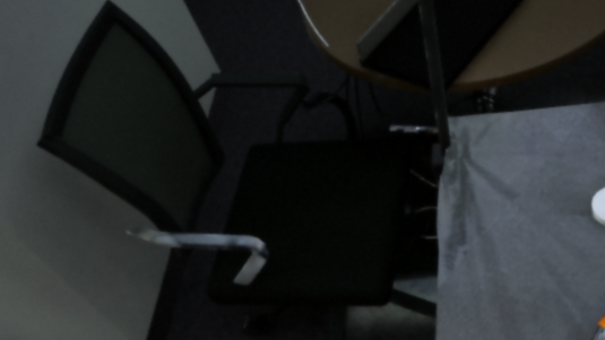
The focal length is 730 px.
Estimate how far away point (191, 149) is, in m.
1.948
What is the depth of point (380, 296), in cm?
167.1
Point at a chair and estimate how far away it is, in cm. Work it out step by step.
Location: (348, 230)
Endpoints: (83, 36), (423, 315)
Span in the image = √((423 - 83)² + (315 - 36)²) = 440 px
Real span ≈ 110.4 cm
Depth = focal length · real span / span in the image = 730 · 110.4 / 440 = 183.2 cm
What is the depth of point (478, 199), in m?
1.413
